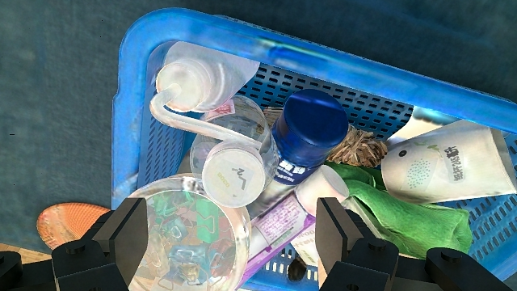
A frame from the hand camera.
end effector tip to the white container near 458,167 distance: 22.1 cm.
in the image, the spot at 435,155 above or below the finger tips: Above.
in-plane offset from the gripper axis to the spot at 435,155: Right: 16.2 cm, down: 1.5 cm.
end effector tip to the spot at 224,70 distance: 12.2 cm.
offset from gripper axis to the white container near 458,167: Right: 17.3 cm, down: 2.2 cm.
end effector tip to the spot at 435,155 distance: 22.0 cm.
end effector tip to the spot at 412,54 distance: 24.1 cm.
